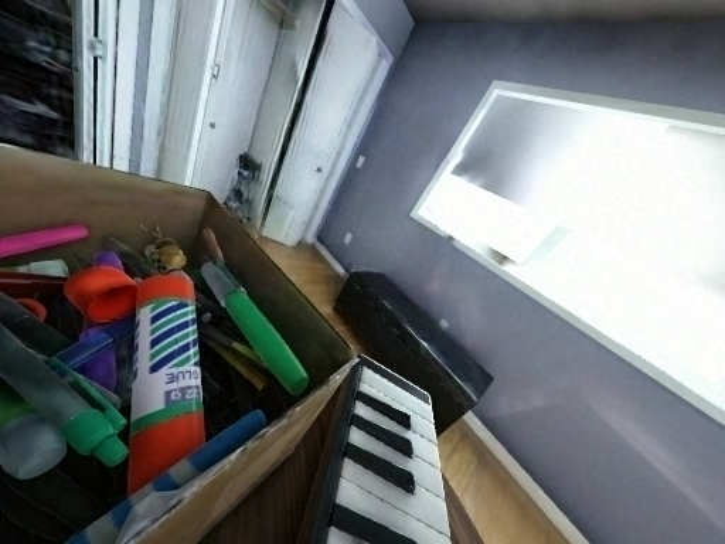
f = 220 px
the orange cap near x=116, y=299 distance from viewpoint - 5.6in
distance the spot at x=235, y=541 to the glue stick near x=180, y=421 - 3.5in
farther target (the glue stick near x=180, y=421, the green highlighter near x=245, y=312) - the green highlighter
3D dist the green highlighter near x=245, y=312 to the orange cap near x=116, y=299 - 3.1in
distance from camera to the long black box near x=366, y=308 - 68.6in
